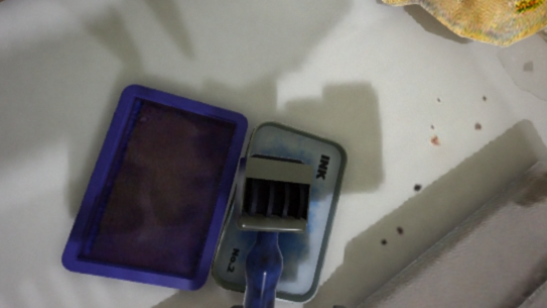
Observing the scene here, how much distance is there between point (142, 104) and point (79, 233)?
0.08 m

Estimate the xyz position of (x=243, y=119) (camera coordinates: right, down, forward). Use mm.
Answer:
(-20, -22, 163)

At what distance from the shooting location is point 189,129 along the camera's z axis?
16.0 cm

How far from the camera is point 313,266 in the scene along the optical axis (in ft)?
0.56

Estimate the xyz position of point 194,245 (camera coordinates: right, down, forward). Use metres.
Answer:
(-0.047, 0.054, 0.156)

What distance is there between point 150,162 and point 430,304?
178mm

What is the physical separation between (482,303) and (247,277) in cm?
12.0

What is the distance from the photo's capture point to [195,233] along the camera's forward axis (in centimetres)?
15.6

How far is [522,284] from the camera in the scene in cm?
12.8

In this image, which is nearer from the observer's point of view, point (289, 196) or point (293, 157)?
point (289, 196)

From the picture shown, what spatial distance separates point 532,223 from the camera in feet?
0.51

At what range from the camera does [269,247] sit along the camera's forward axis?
14.4cm

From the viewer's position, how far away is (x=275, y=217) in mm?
143

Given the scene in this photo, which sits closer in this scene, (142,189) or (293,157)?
(142,189)

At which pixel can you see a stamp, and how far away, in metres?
(286, 201), 0.141 metres

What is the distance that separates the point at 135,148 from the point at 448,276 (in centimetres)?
20.1

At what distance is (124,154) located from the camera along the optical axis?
15.3 centimetres
